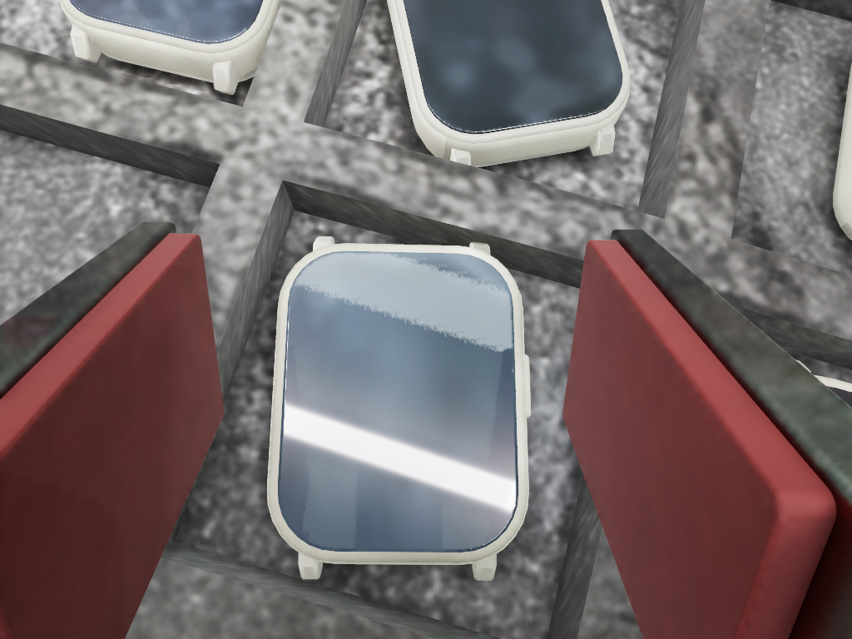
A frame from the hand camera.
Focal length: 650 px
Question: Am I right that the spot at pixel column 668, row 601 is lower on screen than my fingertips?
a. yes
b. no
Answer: a.

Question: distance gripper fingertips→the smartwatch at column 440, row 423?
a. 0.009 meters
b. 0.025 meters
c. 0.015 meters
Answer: b.

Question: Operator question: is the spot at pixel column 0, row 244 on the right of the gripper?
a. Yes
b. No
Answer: b.

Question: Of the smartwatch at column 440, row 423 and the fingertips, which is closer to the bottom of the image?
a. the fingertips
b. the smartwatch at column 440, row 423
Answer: b.

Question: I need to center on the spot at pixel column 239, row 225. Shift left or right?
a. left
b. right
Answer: a.

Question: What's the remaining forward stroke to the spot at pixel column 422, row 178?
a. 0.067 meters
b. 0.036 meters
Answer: b.

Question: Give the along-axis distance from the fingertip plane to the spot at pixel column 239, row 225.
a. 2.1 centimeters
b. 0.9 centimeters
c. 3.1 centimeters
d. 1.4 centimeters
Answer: c.

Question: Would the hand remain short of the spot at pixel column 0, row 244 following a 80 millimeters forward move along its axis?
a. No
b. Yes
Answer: a.

